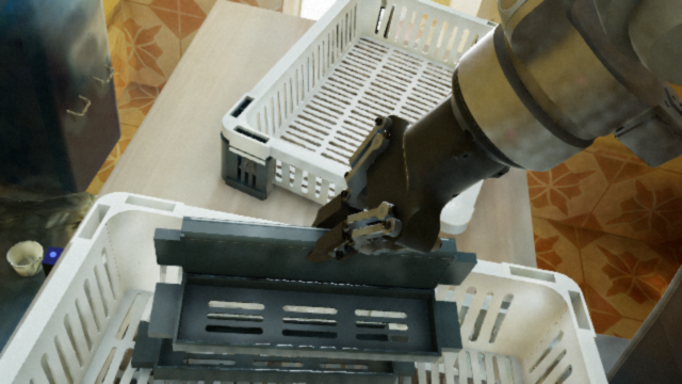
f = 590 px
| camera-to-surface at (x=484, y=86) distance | 10.8 inches |
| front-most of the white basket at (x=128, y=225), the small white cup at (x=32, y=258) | the white basket |
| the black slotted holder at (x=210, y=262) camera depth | 16.9 inches |
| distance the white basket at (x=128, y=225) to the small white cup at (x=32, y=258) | 23.3 inches |
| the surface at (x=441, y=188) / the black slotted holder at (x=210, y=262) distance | 7.4 inches |
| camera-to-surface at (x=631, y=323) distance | 62.8 inches |
